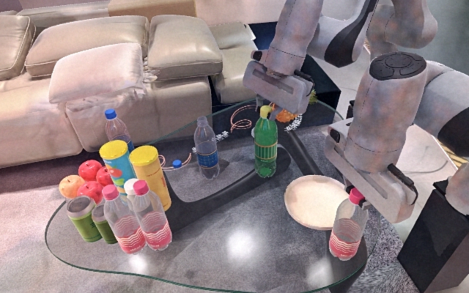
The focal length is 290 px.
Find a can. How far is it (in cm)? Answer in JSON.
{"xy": [76, 207], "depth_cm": 73.0}
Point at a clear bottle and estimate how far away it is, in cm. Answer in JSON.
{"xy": [204, 149], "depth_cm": 86.0}
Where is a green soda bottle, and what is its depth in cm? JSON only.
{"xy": [267, 155], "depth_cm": 81.5}
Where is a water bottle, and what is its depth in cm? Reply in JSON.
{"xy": [114, 202], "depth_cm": 64.2}
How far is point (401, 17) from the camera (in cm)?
91.6
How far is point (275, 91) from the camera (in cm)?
71.0
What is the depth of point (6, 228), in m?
1.314
